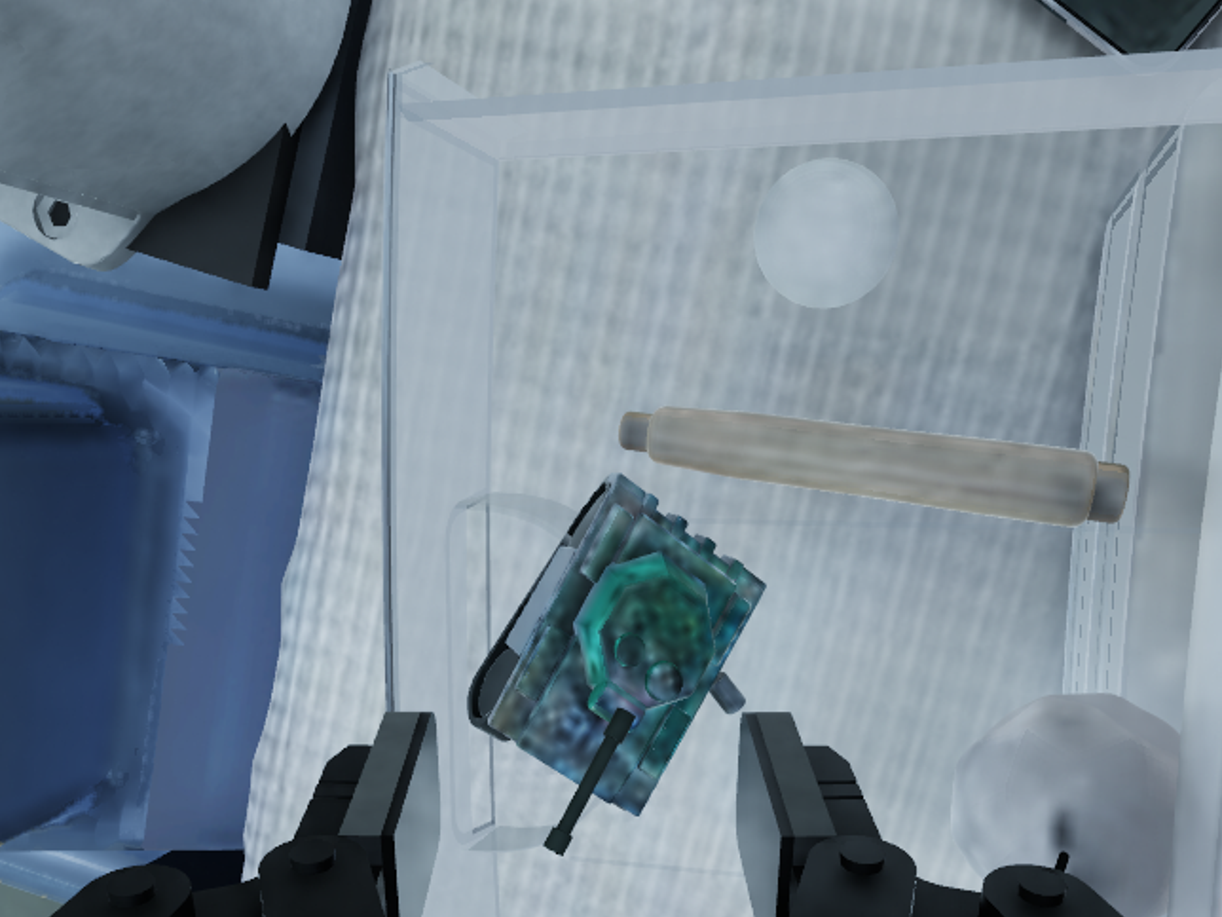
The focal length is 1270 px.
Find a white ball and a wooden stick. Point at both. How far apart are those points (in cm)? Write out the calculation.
White ball: pixel (822, 245), depth ≈ 21.0 cm
Wooden stick: pixel (959, 469), depth ≈ 22.0 cm
Offset across the image ≈ 4.4 cm
Depth offset = 22.0 − 21.0 = 1.0 cm
Straight-line distance = √(offset across the image² + depth offset²) = √(4.4² + 1.0²) = 4.5 cm
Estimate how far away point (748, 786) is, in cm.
17.6
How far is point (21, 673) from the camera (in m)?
0.542
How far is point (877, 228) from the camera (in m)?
0.211
